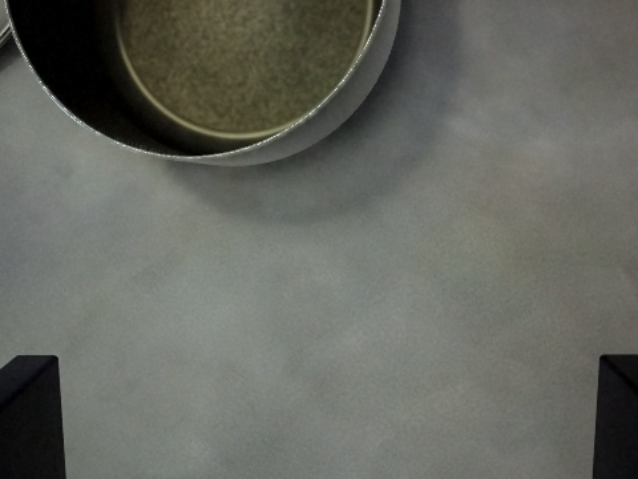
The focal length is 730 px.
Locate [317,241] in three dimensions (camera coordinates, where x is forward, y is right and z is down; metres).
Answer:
(0.369, -0.001, 0.001)

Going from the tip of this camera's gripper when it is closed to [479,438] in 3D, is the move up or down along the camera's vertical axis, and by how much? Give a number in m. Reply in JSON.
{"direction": "down", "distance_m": 0.071}

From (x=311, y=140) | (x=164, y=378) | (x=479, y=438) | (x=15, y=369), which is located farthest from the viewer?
(x=164, y=378)

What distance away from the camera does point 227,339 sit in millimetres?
379

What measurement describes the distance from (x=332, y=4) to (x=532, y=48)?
3.87 inches

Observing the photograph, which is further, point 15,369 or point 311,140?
point 311,140

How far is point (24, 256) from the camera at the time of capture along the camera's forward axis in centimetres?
39.5

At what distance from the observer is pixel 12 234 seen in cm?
39.5

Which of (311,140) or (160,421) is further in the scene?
(160,421)

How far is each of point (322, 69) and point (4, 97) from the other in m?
0.172

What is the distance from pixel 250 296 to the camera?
376 mm

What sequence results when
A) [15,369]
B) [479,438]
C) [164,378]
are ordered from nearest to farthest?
[15,369] → [479,438] → [164,378]

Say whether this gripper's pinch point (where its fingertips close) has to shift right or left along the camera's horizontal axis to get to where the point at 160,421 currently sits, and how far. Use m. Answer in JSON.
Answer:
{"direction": "left", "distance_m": 0.085}

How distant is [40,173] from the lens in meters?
0.391

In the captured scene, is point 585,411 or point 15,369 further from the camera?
point 585,411

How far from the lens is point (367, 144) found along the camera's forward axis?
362 mm

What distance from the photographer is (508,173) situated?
0.352 metres

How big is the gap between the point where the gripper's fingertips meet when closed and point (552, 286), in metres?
0.246

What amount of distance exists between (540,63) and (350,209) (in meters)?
0.115

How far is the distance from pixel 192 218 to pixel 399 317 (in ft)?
0.385

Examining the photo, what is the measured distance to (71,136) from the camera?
1.270 feet

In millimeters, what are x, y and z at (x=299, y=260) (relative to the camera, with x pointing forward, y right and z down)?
(371, -10, 10)

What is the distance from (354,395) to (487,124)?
15.0cm

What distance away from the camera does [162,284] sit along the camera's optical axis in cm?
38.3

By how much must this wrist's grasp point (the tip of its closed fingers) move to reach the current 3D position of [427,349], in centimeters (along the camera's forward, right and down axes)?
(23.1, 5.2, 2.7)

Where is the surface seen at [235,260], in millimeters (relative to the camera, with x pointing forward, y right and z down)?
(376, -43, 11)

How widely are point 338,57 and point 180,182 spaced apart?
0.103 metres
